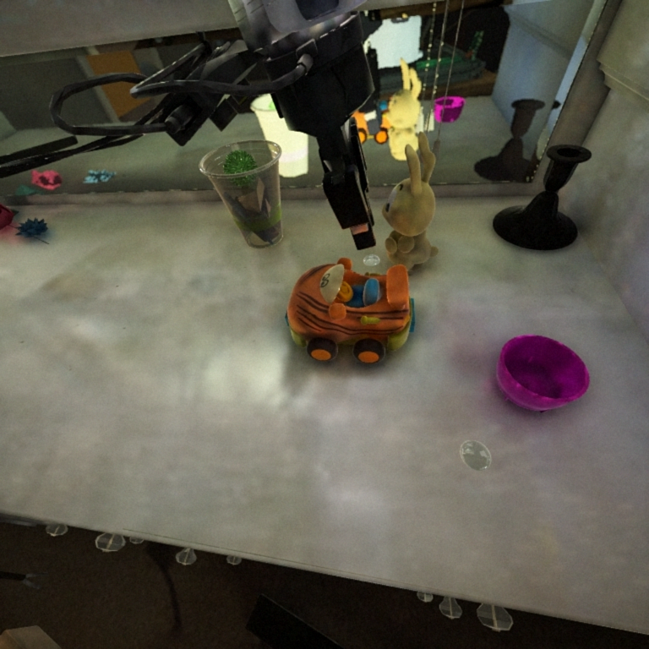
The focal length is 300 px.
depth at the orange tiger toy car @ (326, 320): 260 mm
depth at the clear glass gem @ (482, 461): 218 mm
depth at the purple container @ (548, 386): 253 mm
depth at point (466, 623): 775 mm
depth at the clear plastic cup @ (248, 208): 362 mm
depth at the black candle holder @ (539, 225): 366 mm
